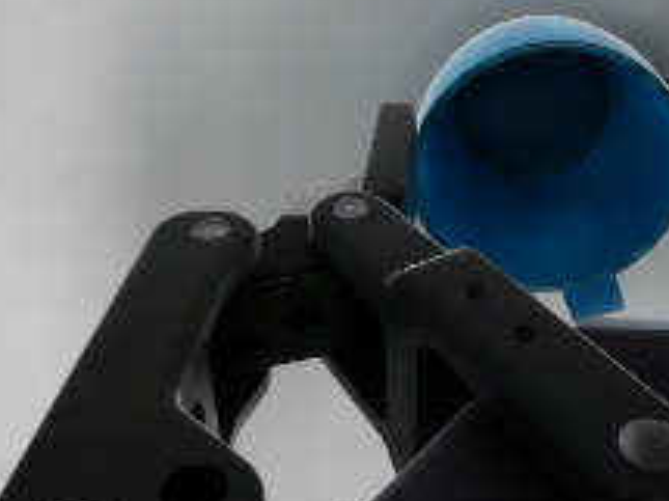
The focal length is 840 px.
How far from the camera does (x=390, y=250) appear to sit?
0.353 ft

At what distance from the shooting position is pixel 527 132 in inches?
7.96

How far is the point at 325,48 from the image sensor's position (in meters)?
0.20

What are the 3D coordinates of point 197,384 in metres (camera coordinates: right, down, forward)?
(-0.015, 0.015, 0.099)

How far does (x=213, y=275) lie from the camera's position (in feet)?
0.35

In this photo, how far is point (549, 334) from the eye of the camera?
86 millimetres

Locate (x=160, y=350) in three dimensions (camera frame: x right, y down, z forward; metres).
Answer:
(-0.018, 0.010, 0.095)

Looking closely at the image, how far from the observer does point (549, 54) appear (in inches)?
7.52

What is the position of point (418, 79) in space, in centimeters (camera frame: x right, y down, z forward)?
(2.1, -4.2, 20.2)

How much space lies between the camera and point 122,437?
0.278 ft

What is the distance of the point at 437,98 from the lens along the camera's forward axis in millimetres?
162

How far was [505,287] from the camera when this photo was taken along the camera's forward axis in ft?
0.30
